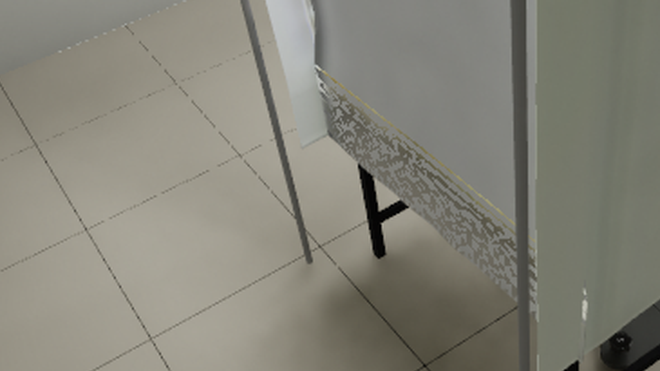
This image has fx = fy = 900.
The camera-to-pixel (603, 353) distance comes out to 243 cm.
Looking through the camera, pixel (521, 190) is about 144 cm away.
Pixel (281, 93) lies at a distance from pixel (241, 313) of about 113 cm.
